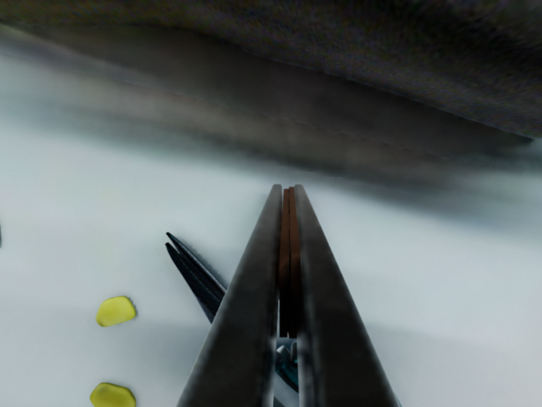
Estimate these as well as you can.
(1) What's the distance from my viewpoint to the surface at [219, 28] (mm)?
Solution: 76
(2) what depth is the small yellow scrap at [107, 312] at
Report lengths in mm.
Solution: 109
(3) How far does the camera sit from the green handled scissors at [197, 275] (mm)?
Solution: 97
(4) distance from camera to the surface at [398, 105] (mm)?
Solution: 83
(5) How long would a straight line from the surface at [219, 28] to the small yellow scrap at [107, 312] be (mm)?
Solution: 142
